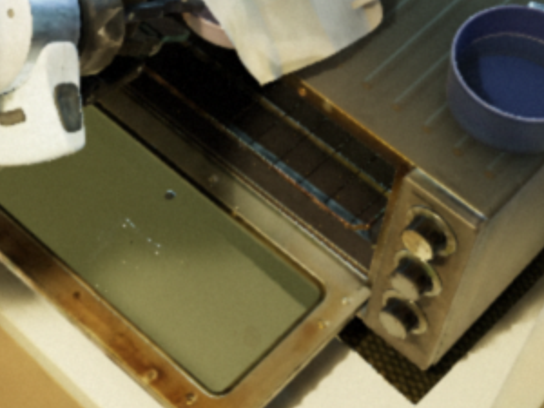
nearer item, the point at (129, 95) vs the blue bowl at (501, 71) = The blue bowl at (501, 71).
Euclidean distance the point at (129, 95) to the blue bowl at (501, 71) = 15 inches.
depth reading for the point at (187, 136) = 48 inches.
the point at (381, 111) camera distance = 40 inches.
